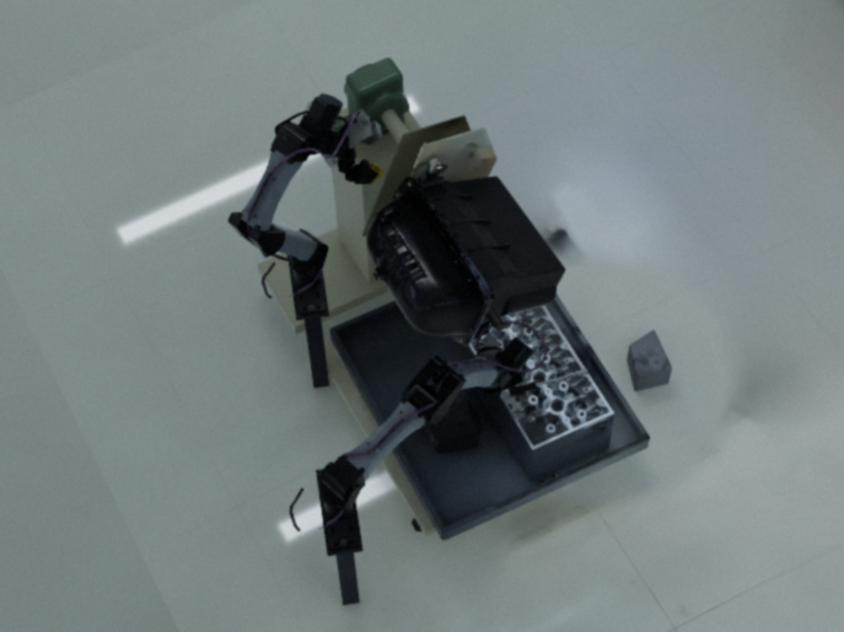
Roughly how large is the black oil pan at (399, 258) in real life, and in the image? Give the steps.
Actual span ~ 35.4 cm
Opposite edges: (380, 208), (472, 340)
Span in the image = sqrt((472 - 380)**2 + (340 - 208)**2) = 161 px
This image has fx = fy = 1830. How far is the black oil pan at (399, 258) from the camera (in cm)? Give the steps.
Distance = focal length * actual span / span in the image = 1830 * 35.4 / 161 = 402.4 cm
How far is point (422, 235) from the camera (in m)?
4.031
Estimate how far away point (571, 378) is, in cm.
457.1
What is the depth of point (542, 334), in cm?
464.8
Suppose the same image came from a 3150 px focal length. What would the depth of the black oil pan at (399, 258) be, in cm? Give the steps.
Distance = focal length * actual span / span in the image = 3150 * 35.4 / 161 = 692.6 cm
